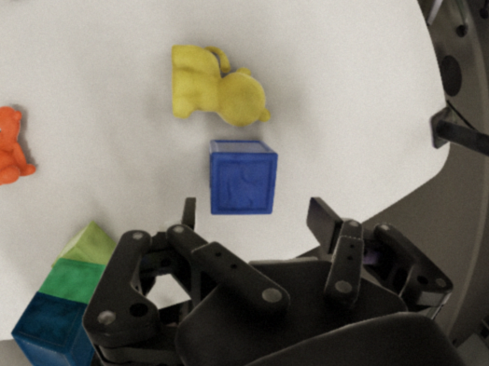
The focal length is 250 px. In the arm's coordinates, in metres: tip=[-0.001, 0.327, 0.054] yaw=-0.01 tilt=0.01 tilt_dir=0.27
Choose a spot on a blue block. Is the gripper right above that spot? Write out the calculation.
Blue block: at (244, 191)
Going straight down, the gripper lands at: (244, 184)
Error right in the image ≈ 0.000 m
Error up in the image ≈ -0.005 m
Image right, in the arm's axes = (cos(yaw), sin(yaw)) = (cos(-0.01), sin(-0.01)) = (1.000, -0.010)
Image up, in the arm's axes = (-sin(yaw), cos(yaw)) = (0.010, 1.000)
Move = error right × image right + error up × image up = 0.000 × (1.000, -0.010) + (-0.005) × (0.010, 1.000) = (0.000, -0.005) m
New position = tip + move = (-0.001, 0.327) + (0.000, -0.005) = (-0.001, 0.322) m
Length of the move = √(0.000² + (-0.005)²) = 0.005 m
Lined up (within 0.02 m)? 0.005 < 0.02, so yes
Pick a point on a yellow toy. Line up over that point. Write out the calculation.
Yellow toy: at (199, 85)
Going straight down, the gripper lands at: (244, 184)
Error right in the image ≈ -0.036 m
Error up in the image ≈ 0.079 m
Image right, in the arm's axes = (cos(yaw), sin(yaw)) = (cos(-0.01), sin(-0.01)) = (1.000, -0.010)
Image up, in the arm's axes = (-sin(yaw), cos(yaw)) = (0.010, 1.000)
Move = error right × image right + error up × image up = -0.036 × (1.000, -0.010) + 0.079 × (0.010, 1.000) = (-0.035, 0.079) m
New position = tip + move = (-0.001, 0.327) + (-0.035, 0.079) = (-0.036, 0.406) m
Length of the move = √((-0.035)² + 0.079²) = 0.086 m
Lined up before the move (within 0.02 m)? 0.086 ≥ 0.02, so no
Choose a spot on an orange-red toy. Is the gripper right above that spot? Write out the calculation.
Orange-red toy: at (6, 159)
Going straight down, the gripper lands at: (244, 184)
Error right in the image ≈ -0.241 m
Error up in the image ≈ 0.022 m
Image right, in the arm's axes = (cos(yaw), sin(yaw)) = (cos(-0.01), sin(-0.01)) = (1.000, -0.010)
Image up, in the arm's axes = (-sin(yaw), cos(yaw)) = (0.010, 1.000)
Move = error right × image right + error up × image up = -0.241 × (1.000, -0.010) + 0.022 × (0.010, 1.000) = (-0.241, 0.024) m
New position = tip + move = (-0.001, 0.327) + (-0.241, 0.024) = (-0.242, 0.351) m
Length of the move = √((-0.241)² + 0.024²) = 0.242 m
Lined up (within 0.02 m)? 0.242 ≥ 0.02, so no
